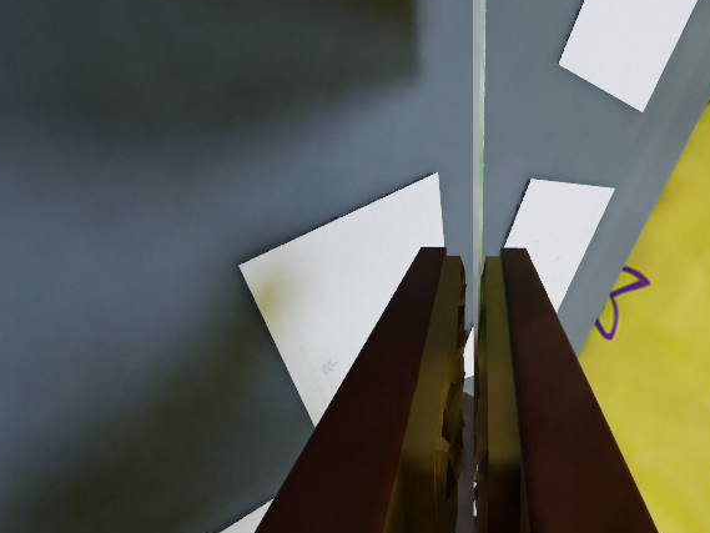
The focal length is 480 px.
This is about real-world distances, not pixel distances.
The vector from the spot at (0, 19) to the spot at (293, 297) has a length of 11 cm.
The spot at (248, 276) sits 19 cm from the camera.
Measured from the camera, the spot at (25, 39) is 13 cm away.
The range from the camera to the spot at (293, 297) is 20 cm.
Checking the spot at (161, 114) against the spot at (232, 321), the farther from the camera turns out to be the spot at (232, 321).
Between the spot at (232, 321) and the spot at (25, 39), the distance is 10 cm.
